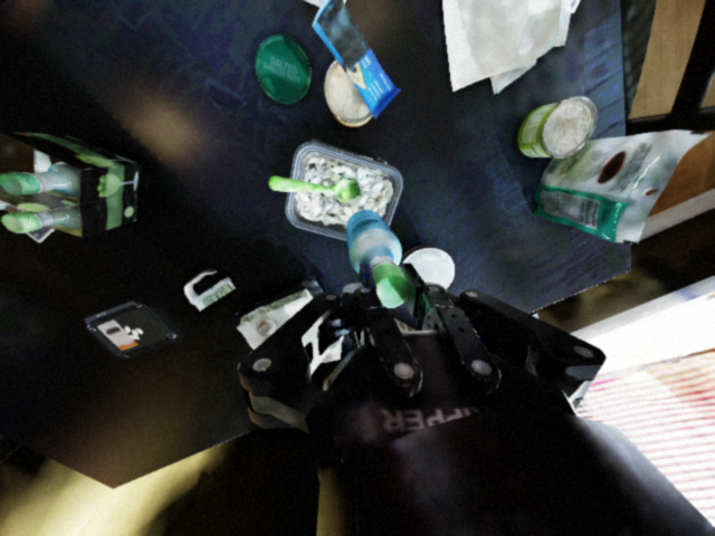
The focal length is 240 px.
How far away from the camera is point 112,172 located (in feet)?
1.25

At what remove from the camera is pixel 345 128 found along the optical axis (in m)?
0.42

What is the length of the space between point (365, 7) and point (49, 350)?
1.02m

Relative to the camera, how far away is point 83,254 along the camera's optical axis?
0.50 metres

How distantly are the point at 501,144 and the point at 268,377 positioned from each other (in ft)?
1.77

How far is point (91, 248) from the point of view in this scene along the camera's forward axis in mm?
496

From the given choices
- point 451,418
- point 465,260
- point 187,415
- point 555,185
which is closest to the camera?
point 451,418

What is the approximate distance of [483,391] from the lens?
7.4cm

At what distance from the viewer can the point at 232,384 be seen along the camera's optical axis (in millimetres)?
680

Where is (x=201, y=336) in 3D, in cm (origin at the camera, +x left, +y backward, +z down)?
(39.3, -60.4, 17.3)

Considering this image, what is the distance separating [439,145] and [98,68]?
567 millimetres

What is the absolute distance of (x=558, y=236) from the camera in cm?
52.7

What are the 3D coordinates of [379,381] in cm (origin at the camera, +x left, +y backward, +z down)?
(-0.7, -7.8, 3.7)

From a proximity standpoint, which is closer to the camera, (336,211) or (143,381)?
(336,211)

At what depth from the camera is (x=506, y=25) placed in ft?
1.19

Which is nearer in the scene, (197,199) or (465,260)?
(197,199)

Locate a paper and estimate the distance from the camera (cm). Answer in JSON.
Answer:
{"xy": [480, 51], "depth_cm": 37.6}

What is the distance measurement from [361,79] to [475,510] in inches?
16.64
